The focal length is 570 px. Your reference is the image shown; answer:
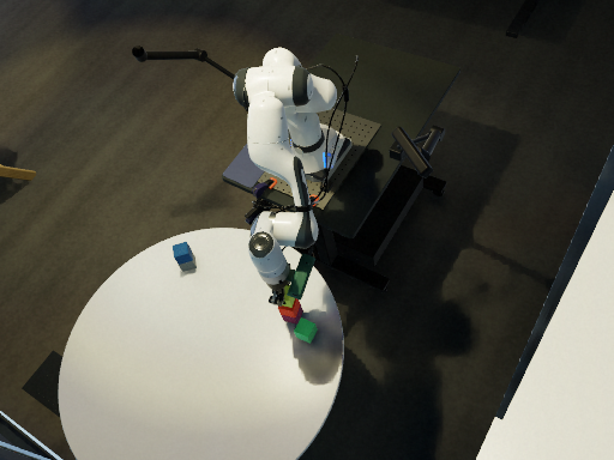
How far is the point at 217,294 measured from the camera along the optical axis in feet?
6.699

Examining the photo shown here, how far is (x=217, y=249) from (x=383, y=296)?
0.935 metres

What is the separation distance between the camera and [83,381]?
194.4 centimetres

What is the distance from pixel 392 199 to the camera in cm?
277.9

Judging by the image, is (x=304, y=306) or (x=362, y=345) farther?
(x=362, y=345)

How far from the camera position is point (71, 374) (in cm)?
196.5

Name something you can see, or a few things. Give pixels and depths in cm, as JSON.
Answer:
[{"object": "dark blue cube", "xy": [180, 249], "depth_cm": 203.8}, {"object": "green cube", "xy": [307, 334], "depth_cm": 184.6}]

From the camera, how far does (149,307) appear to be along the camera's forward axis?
2058 millimetres

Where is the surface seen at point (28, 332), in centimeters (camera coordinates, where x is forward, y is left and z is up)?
(293.1, 142.4, -52.4)

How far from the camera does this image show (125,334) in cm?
201.4

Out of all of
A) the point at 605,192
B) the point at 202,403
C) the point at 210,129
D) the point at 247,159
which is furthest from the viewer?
the point at 210,129

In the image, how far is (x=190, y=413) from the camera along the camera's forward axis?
5.984 feet

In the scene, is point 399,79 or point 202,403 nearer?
point 202,403

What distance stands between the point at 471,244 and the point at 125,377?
171.0 cm

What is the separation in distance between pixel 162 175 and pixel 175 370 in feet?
5.573

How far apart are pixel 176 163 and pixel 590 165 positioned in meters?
2.264

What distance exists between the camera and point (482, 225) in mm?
2839

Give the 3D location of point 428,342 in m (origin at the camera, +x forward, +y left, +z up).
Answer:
(2.567, -0.545, -0.502)
